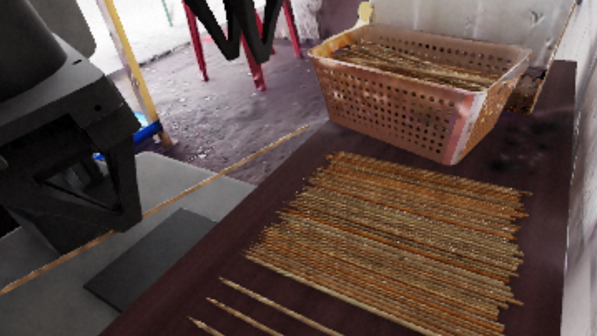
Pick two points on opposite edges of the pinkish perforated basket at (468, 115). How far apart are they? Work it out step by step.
Real size ~ 24.8 cm
Opposite edges: (316, 79), (503, 108)
Size in pixels = sqrt((503 - 316)**2 + (108 - 79)**2) = 189 px
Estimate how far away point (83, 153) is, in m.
0.173
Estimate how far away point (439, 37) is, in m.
0.487
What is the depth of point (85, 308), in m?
0.504
